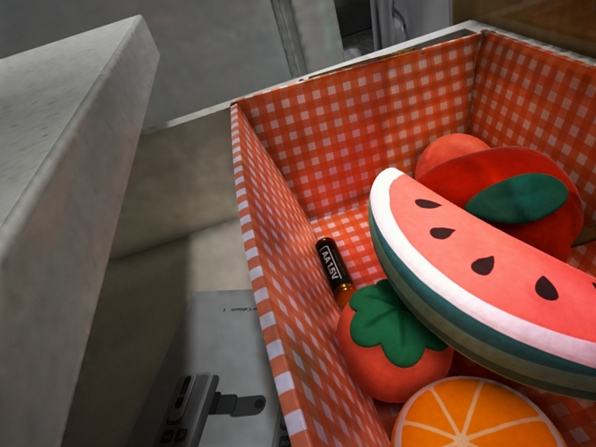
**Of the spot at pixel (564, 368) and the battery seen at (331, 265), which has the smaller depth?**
The spot at pixel (564, 368) is nearer.

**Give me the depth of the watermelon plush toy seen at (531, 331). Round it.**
About 12 centimeters from the camera.

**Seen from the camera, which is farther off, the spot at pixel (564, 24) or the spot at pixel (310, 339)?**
The spot at pixel (564, 24) lies farther out.

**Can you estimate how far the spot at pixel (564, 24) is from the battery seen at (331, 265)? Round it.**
My estimate is 19 centimeters.

